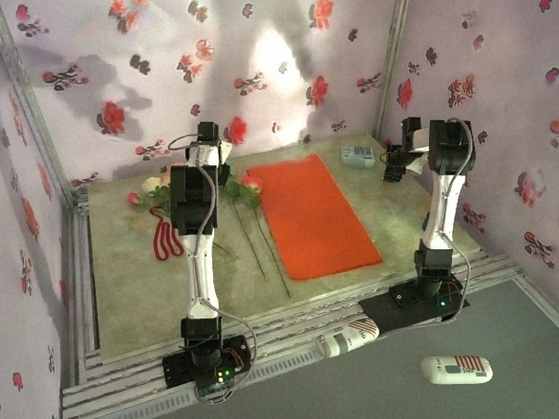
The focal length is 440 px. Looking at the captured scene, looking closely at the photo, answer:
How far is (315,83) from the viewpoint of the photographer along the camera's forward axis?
1.59 m

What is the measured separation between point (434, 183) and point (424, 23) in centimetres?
67.2

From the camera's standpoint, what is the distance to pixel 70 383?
1.04m

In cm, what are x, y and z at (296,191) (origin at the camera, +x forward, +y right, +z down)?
(150.6, 5.9, -6.2)

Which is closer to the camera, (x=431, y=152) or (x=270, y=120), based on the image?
(x=431, y=152)

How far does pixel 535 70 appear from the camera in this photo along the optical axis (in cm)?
110.1

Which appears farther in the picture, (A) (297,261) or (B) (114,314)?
(A) (297,261)

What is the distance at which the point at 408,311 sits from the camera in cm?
114.3

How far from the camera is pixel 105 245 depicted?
130.8 centimetres

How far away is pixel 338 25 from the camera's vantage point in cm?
148.5

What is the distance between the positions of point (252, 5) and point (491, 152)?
0.85 metres

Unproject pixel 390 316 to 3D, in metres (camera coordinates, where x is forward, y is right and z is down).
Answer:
(1.132, 0.288, 0.276)

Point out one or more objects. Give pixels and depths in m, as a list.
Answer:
- orange rectangular sheet (294, 214): 1.414 m
- printed glasses case (456, 367): 0.987 m
- rose (154, 184): 1.456 m
- light blue calculator (367, 160): 1.593 m
- red ribbon (168, 235): 1.342 m
- artificial flower (249, 185): 1.458 m

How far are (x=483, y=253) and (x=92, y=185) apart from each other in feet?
4.29

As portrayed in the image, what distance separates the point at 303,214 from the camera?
1416mm

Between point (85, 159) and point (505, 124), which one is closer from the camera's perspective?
point (505, 124)

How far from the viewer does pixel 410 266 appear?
4.164ft

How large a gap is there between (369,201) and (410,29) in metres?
0.62
